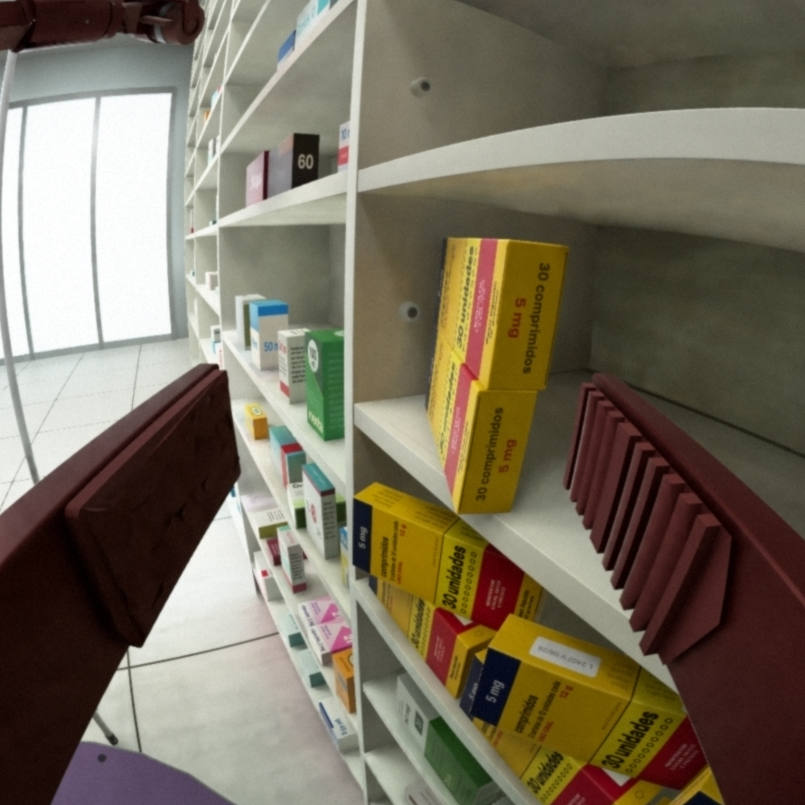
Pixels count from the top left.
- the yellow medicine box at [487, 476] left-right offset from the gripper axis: 3.0 cm right.
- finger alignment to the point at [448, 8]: 2.4 cm right; 18.7 cm up.
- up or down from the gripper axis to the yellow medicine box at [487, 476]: Down.
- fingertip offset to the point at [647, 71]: 19.2 cm right; 17.9 cm up; 28.4 cm forward.
